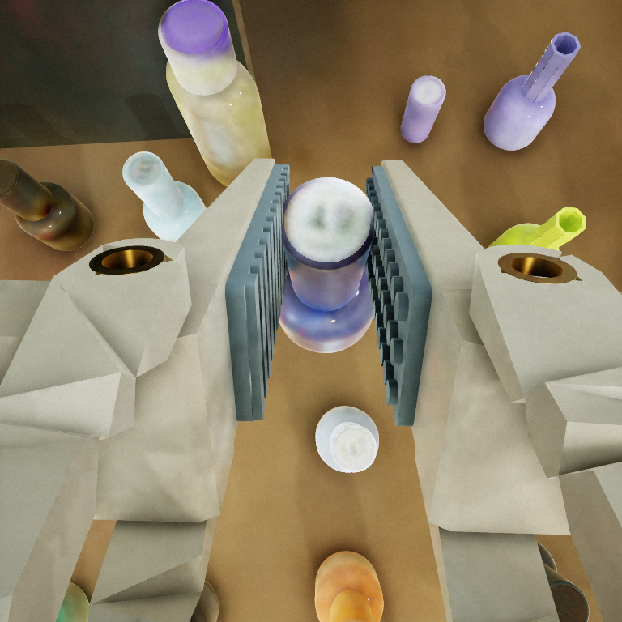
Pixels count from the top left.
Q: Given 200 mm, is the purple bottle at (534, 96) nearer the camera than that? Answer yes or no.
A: No.
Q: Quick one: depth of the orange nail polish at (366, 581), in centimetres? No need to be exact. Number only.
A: 21
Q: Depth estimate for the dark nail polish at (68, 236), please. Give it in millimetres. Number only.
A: 252
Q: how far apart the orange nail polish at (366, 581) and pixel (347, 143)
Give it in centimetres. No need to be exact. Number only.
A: 22
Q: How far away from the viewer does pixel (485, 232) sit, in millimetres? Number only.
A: 267
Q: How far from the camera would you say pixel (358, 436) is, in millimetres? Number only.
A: 183
